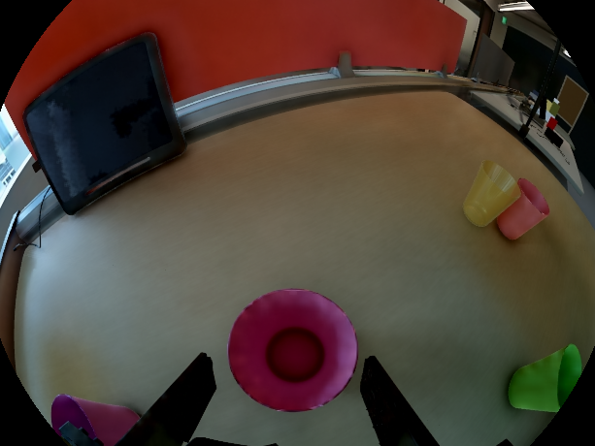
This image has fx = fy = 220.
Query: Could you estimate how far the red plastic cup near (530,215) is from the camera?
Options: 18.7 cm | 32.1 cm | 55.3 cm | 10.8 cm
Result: 18.7 cm
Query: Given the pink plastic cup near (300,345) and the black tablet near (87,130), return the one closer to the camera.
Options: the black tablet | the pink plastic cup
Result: the pink plastic cup
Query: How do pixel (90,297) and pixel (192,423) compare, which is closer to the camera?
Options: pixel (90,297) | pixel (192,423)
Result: pixel (192,423)
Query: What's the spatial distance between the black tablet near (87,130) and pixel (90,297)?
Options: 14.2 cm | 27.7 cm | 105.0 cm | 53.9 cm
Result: 27.7 cm
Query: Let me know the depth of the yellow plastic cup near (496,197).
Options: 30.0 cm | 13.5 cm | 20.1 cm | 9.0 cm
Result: 20.1 cm
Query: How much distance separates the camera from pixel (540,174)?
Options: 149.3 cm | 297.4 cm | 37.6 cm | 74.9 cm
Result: 37.6 cm
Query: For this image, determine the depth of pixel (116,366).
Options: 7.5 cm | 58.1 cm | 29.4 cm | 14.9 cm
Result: 14.9 cm
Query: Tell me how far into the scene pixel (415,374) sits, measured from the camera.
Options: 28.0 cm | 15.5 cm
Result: 15.5 cm
